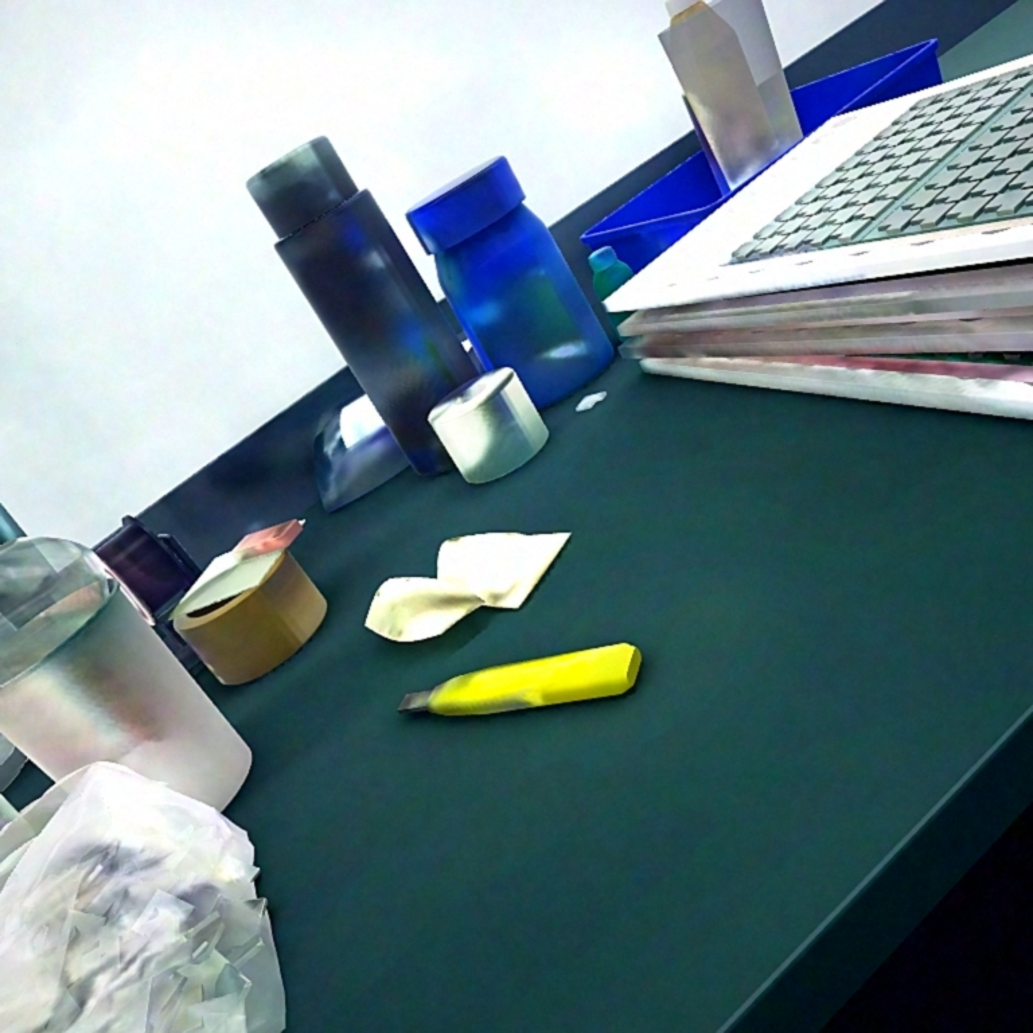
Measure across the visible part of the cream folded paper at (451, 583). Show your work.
Actual span ≈ 12.1 cm
Endpoints: (368, 613), (563, 545)
Span in pixels = √((563 - 368)² + (613 - 545)²) = 207 px
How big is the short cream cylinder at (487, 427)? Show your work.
Actual span ≈ 7.1 cm
Endpoints: (447, 451), (531, 401)
Span in pixels = √((531 - 447)² + (451 - 401)²) = 98 px
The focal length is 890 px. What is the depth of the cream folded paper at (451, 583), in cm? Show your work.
Distance from the camera = focal length × actual span / span in pixels = 890 × 12.1 / 207 = 52.0 cm
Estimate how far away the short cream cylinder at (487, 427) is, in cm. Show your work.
Distance from the camera = focal length × actual span / span in pixels = 890 × 7.1 / 98 = 64.5 cm
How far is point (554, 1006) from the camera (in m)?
0.27
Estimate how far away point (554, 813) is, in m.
0.34
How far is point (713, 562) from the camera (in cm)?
42.1
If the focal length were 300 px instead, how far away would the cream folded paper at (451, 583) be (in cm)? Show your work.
Distance from the camera = focal length × actual span / span in pixels = 300 × 12.1 / 207 = 17.5 cm
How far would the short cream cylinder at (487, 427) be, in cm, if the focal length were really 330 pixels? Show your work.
Distance from the camera = focal length × actual span / span in pixels = 330 × 7.1 / 98 = 23.9 cm
